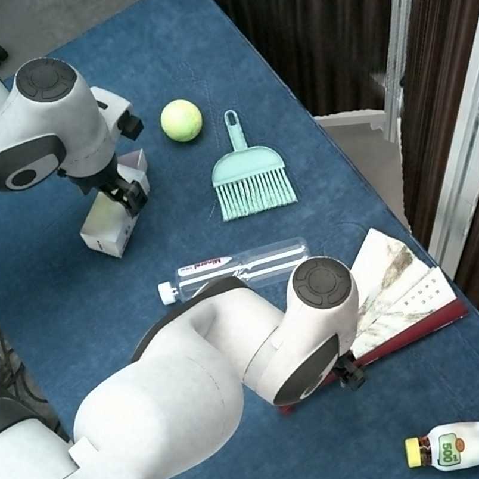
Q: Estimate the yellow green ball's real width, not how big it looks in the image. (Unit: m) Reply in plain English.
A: Best guess: 0.07 meters.
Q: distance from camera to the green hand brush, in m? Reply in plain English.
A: Maybe 1.54 meters.
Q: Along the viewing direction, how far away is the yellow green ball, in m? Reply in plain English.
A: Approximately 1.51 meters.
